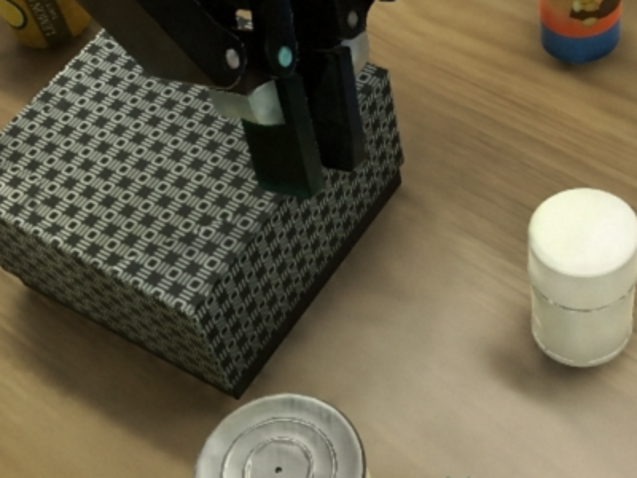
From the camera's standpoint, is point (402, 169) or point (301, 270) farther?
point (402, 169)

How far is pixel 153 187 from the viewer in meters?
0.363

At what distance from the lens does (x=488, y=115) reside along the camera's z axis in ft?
1.428

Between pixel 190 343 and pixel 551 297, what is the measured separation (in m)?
0.114

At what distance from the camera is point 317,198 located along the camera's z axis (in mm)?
368

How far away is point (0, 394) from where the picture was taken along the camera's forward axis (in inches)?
15.69

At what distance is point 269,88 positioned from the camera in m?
0.296

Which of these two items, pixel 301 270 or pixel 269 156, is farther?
pixel 301 270

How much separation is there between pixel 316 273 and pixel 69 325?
0.096 meters

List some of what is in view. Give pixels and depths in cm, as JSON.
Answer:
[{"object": "blue toy bottle", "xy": [578, 8], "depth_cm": 41.9}, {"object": "white jar", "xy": [609, 324], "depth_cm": 34.2}, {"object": "tin can", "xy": [257, 474], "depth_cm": 28.9}]

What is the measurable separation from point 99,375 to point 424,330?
0.117 m

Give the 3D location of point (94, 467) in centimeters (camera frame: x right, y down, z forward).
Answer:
(-7.5, 7.7, 37.4)

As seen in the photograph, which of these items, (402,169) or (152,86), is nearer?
(152,86)

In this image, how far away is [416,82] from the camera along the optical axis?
45.3cm

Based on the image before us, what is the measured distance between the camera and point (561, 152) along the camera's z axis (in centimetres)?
41.8

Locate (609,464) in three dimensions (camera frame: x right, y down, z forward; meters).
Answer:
(0.091, 0.071, 0.340)

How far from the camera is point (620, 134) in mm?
418

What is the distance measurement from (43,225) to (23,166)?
0.094ft
